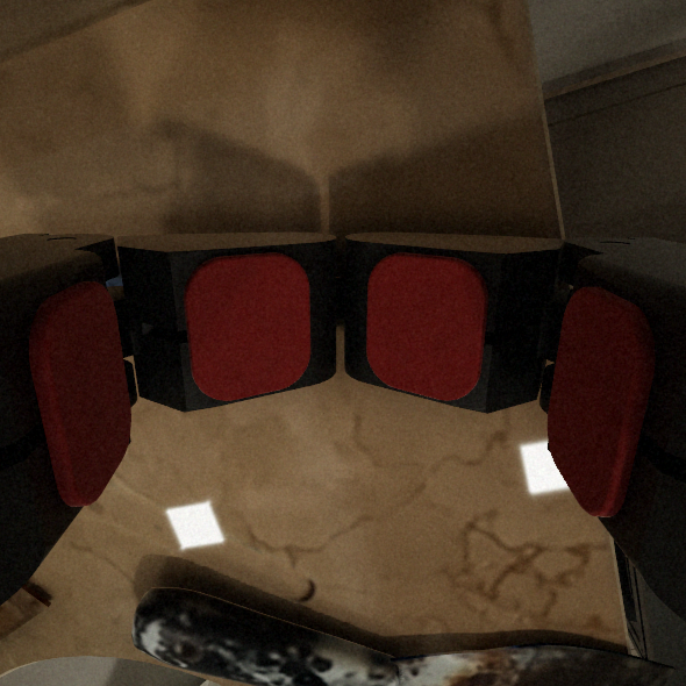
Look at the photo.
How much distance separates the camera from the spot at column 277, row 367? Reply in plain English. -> 119 millimetres from the camera.
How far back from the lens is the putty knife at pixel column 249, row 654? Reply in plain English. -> 181 millimetres from the camera.
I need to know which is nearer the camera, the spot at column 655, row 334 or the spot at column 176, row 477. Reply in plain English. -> The spot at column 655, row 334 sits closer.
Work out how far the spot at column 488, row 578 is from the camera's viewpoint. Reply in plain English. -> Approximately 177 millimetres.
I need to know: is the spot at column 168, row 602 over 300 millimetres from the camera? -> Nope
